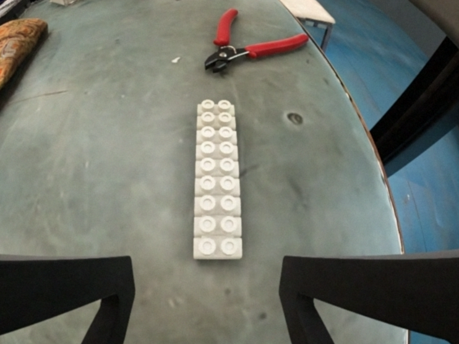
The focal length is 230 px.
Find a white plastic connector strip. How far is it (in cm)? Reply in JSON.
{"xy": [210, 222], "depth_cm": 11.1}
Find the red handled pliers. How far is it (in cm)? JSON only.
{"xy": [224, 29], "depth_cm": 17.3}
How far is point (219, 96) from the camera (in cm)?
15.5
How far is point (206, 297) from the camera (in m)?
0.112
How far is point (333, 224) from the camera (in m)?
0.124
